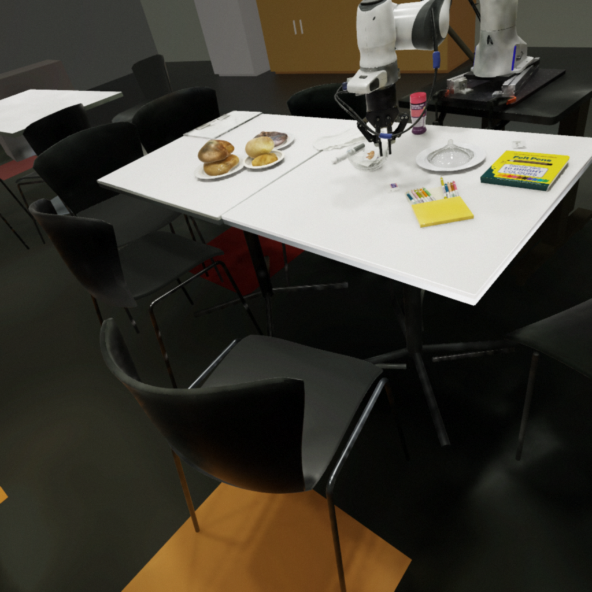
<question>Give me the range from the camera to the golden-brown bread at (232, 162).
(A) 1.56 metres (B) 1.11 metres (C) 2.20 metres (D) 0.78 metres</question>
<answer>A</answer>
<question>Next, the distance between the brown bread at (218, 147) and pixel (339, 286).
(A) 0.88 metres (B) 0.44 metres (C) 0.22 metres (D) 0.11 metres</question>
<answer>A</answer>
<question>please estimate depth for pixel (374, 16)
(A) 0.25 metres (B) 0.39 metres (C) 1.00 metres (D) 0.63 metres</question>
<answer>C</answer>
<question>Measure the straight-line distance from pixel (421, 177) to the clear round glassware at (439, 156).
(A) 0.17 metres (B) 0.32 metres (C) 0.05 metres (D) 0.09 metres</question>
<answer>D</answer>
